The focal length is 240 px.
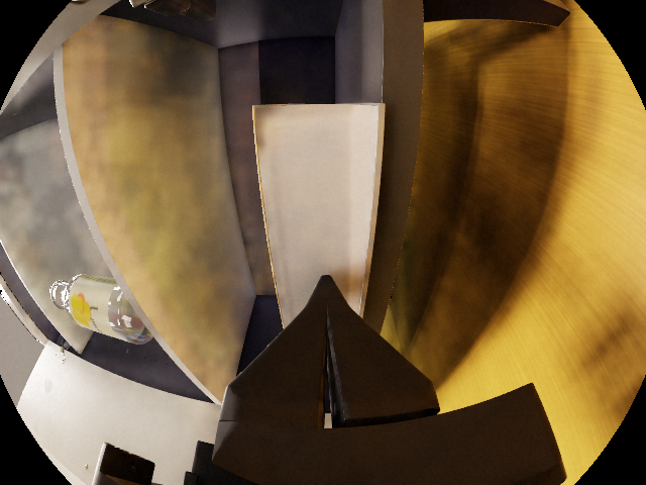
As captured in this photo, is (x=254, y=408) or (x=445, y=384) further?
(x=445, y=384)

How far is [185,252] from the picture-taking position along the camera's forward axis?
254 mm

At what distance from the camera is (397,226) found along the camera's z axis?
0.104 m

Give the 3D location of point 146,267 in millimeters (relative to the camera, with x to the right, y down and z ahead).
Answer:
(-164, 23, 182)

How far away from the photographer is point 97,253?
0.449m

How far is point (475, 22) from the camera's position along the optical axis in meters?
0.132

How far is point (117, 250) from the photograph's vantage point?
143 millimetres

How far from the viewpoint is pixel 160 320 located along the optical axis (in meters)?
0.196

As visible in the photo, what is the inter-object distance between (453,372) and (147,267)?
0.353 meters

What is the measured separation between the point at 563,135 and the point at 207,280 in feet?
1.336

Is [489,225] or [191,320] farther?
[191,320]

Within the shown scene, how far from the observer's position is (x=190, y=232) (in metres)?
0.266

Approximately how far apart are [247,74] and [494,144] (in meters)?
0.350

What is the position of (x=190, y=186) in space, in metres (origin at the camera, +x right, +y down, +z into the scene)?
(-0.165, -0.070, 0.262)

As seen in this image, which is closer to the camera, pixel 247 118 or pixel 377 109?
pixel 377 109

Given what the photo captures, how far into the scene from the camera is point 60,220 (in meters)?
0.316

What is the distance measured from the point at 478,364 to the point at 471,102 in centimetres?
26.8
